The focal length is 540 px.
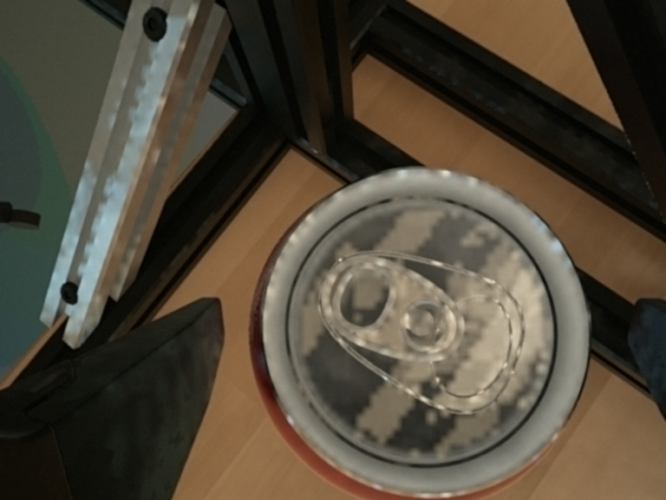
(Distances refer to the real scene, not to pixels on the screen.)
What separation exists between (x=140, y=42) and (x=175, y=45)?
0.041 ft

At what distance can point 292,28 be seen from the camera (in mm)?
132

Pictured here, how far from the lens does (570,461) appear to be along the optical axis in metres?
0.196

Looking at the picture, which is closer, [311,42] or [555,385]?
[555,385]

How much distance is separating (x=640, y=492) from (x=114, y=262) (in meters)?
0.200

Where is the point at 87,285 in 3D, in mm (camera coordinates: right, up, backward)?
(-83, -12, -184)

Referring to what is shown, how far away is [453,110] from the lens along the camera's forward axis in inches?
9.04

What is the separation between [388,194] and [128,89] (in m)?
0.096

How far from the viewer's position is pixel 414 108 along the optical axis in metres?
0.231

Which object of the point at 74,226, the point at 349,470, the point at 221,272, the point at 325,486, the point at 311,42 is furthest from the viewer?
the point at 221,272

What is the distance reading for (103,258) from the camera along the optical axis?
0.177 m

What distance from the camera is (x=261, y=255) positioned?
0.221 metres

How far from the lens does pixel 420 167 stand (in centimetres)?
9.5

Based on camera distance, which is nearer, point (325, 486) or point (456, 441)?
point (456, 441)

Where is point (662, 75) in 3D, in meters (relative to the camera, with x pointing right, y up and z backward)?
(0.052, 0.028, -0.086)

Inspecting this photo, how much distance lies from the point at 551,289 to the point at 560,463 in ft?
0.429

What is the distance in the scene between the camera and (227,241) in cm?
22.3
